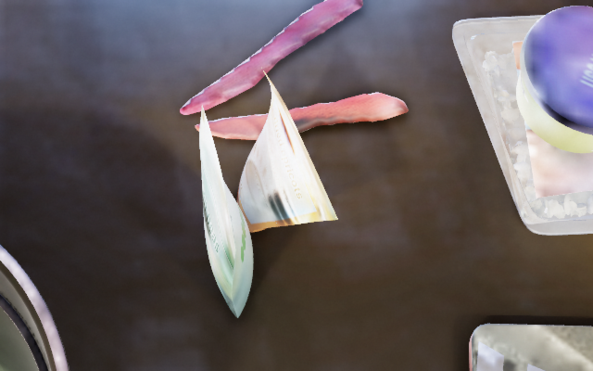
Find the depth of the pinkish-red strip at (287, 36). In cm, please.
=> about 92.9cm
Along the viewing direction, how far away is the green pouch at (224, 238)? In cm, please.
=> about 70.4cm
How far is the orange-red strip at (369, 110) from where the picture was taken? In cm, please.
=> about 90.1cm
Identify whichever of point (137, 175) and the standing snack bag at (277, 190) lies farther from the camera.
=> point (137, 175)
What is the distance between the camera and point (87, 341)? In cm, please.
=> about 84.7cm
Let me know the depth of point (568, 339). In cm, please.
=> about 81.4cm
How much distance separates the camera from point (366, 335)? In cm, please.
=> about 84.4cm
Tell me how far into the scene point (3, 366) sits, measured from the camera. In cm, please.
=> about 78.2cm
